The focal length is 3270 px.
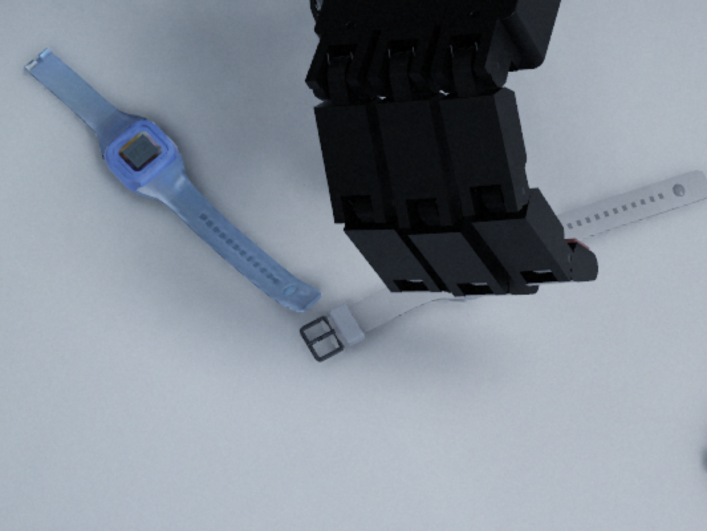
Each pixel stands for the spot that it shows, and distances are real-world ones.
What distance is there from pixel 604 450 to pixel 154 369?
9.23 inches

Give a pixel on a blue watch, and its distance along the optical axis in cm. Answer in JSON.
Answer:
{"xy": [157, 162], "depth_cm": 172.2}

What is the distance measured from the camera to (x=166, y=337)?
169.1cm

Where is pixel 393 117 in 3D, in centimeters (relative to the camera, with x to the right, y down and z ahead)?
(1.9, -6.9, 153.0)

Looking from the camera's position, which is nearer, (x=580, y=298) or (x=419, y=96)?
(x=419, y=96)

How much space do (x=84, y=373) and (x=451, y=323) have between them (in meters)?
0.191

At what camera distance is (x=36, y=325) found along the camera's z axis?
1.697 m

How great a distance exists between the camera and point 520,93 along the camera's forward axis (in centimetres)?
174.6

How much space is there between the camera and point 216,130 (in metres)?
1.743

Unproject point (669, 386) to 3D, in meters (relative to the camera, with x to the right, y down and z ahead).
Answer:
(0.161, 0.062, 1.668)

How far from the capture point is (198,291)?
170.2 centimetres

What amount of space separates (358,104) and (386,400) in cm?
19.7

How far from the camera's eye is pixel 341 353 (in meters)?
1.683

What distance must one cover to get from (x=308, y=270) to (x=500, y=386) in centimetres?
12.0

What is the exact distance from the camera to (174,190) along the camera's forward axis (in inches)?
67.77

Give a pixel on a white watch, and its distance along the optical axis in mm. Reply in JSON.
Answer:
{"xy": [678, 193], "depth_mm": 1712}

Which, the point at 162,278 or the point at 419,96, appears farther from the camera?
the point at 162,278

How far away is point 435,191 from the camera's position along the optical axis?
5.029 feet
